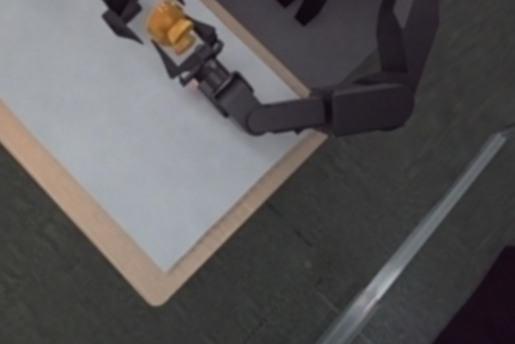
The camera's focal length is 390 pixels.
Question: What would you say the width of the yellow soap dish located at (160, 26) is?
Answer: 6.8 cm.

